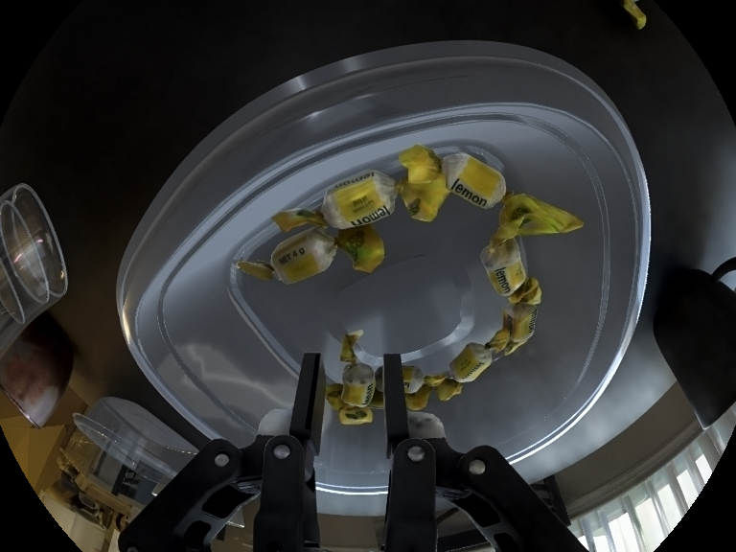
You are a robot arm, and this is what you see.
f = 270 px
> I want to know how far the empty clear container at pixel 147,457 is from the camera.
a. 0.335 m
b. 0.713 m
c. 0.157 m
c
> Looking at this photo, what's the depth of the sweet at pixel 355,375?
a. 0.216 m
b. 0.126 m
b
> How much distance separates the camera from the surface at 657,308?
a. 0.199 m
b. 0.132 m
b
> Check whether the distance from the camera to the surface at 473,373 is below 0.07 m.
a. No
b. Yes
a
